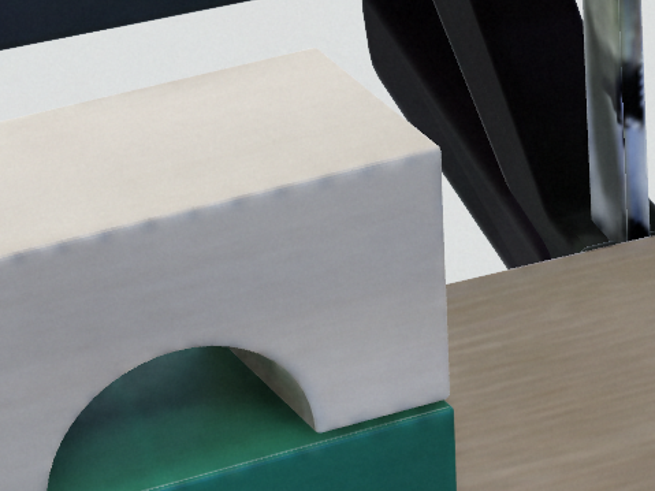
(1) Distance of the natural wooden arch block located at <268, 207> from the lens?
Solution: 49.2 cm.
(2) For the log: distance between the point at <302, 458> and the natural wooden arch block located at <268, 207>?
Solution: 2.9 cm.
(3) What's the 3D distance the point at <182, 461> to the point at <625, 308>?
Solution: 16.4 cm.
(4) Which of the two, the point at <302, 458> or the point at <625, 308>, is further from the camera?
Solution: The point at <625, 308>.
